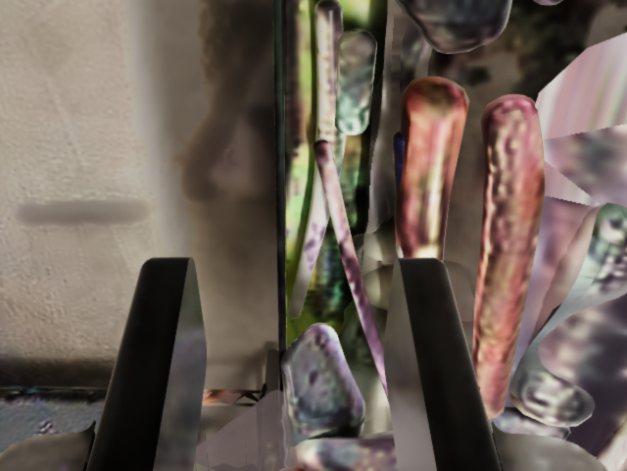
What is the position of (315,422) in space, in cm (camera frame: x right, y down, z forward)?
(0.1, 6.4, 23.6)

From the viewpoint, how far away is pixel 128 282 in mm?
1208

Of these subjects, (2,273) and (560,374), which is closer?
(560,374)

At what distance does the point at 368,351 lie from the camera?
0.278m

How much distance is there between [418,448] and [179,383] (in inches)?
1.13

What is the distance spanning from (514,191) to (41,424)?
3.731 ft

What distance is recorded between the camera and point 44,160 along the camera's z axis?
1.053 meters

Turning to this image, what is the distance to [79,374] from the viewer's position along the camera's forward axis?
4.446 feet

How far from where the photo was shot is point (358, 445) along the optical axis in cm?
23.5

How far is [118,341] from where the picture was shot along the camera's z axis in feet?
4.266

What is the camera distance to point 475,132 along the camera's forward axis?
0.221m

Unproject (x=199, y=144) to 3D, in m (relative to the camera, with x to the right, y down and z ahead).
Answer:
(-0.174, -0.138, 1.040)

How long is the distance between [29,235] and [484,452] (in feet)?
3.879

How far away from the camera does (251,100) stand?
997 millimetres

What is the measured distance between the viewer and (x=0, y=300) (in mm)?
1231

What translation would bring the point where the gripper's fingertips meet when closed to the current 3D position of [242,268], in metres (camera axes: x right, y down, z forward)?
(-0.121, 0.047, 1.092)

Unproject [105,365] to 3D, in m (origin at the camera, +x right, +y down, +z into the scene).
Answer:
(-0.410, 0.256, 1.340)

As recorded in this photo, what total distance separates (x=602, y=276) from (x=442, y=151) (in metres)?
0.053

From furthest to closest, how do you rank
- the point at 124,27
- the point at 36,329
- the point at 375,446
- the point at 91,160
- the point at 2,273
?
1. the point at 36,329
2. the point at 2,273
3. the point at 91,160
4. the point at 124,27
5. the point at 375,446

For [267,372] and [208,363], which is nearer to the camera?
[267,372]

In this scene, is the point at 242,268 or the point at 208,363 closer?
the point at 242,268

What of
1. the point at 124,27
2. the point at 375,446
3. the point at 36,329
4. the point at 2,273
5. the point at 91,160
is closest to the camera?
the point at 375,446

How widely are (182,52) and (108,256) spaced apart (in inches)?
15.88

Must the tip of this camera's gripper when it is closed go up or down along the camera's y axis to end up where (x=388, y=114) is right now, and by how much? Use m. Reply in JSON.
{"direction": "up", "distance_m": 0.047}

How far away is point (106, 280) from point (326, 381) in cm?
103.9

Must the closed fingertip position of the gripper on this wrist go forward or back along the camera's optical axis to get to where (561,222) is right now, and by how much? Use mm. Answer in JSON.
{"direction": "forward", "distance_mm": 85}

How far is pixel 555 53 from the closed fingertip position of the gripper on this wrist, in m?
0.141
